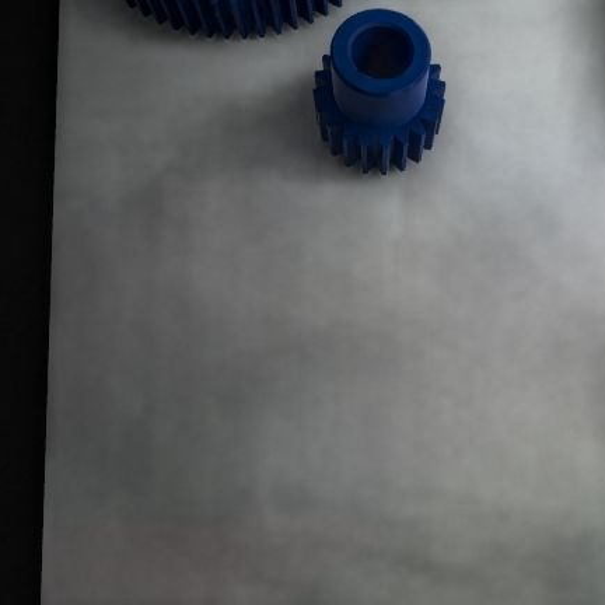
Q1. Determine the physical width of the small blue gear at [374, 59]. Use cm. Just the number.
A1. 2.2

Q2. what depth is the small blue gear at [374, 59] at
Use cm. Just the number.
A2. 10.9

